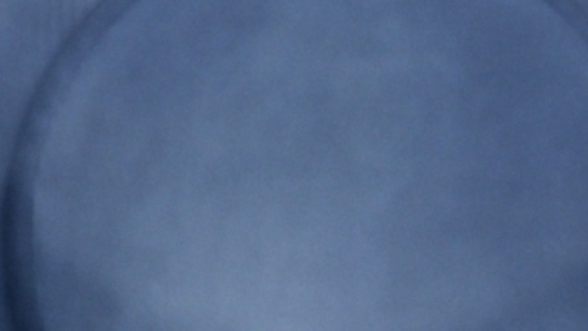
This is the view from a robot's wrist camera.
- What's the spatial distance between pixel (477, 318) and pixel (287, 149)?
Options: 0.024 metres | 0.013 metres
- 0.024 metres
- Say whether pixel (534, 121) is located less than 0.056 metres from the camera that shot this.
Options: Yes | No
- No
- What distance is pixel (477, 318) from the camera at?
Options: 0.056 metres | 0.089 metres
- 0.089 metres
- What depth does the camera see pixel (297, 247) at?
Options: 0.132 metres | 0.061 metres | 0.090 metres
- 0.090 metres
